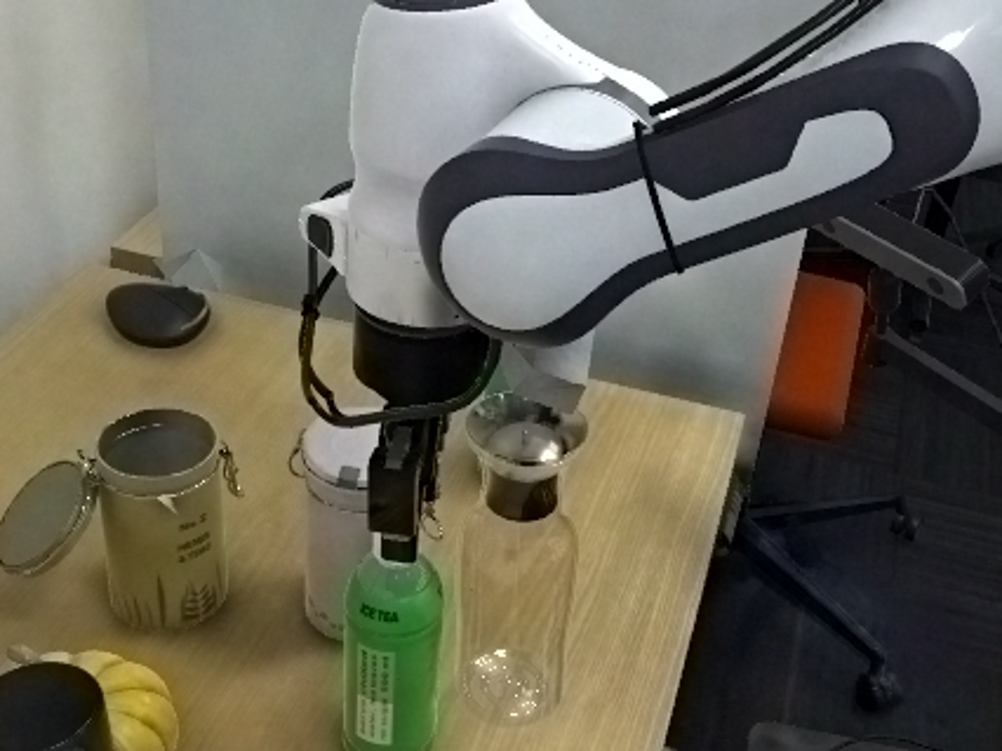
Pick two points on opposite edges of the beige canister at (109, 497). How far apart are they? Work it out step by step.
Real span ≈ 14.6 cm
Edge pixels: (38, 471), (225, 542)
Span in the image = sqrt((225 - 38)^2 + (542 - 471)^2) = 200 px
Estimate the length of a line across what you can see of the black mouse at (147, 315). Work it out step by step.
Real span ≈ 9.9 cm
Edge pixels: (108, 315), (211, 315)
Span in the image = 211 - 108 = 103 px
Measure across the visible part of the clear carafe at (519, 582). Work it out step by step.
Real span ≈ 8.5 cm
Edge pixels: (454, 578), (575, 587)
Span in the image = sqrt((575 - 454)^2 + (587 - 578)^2) = 121 px
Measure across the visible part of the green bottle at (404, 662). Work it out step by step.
Real span ≈ 6.4 cm
Edge pixels: (343, 662), (439, 662)
Span in the image = 439 - 343 = 96 px
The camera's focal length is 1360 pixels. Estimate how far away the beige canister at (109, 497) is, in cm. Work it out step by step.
Depth = focal length * real span / span in the image = 1360 * 14.6 / 200 = 99.3 cm
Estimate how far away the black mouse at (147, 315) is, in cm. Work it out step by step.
Depth = focal length * real span / span in the image = 1360 * 9.9 / 103 = 130.7 cm
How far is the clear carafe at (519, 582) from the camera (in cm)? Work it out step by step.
Depth = focal length * real span / span in the image = 1360 * 8.5 / 121 = 95.5 cm
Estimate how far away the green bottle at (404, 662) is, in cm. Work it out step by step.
Depth = focal length * real span / span in the image = 1360 * 6.4 / 96 = 90.7 cm
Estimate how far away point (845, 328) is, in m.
2.23
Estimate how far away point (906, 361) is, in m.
1.14
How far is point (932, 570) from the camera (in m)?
2.47
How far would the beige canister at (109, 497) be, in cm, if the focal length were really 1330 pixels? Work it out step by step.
Depth = focal length * real span / span in the image = 1330 * 14.6 / 200 = 97.1 cm
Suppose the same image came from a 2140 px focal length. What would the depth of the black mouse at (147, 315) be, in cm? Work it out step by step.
Depth = focal length * real span / span in the image = 2140 * 9.9 / 103 = 205.7 cm
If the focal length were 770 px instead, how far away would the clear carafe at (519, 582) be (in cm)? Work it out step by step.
Depth = focal length * real span / span in the image = 770 * 8.5 / 121 = 54.1 cm
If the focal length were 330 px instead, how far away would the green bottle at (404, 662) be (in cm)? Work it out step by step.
Depth = focal length * real span / span in the image = 330 * 6.4 / 96 = 22.0 cm
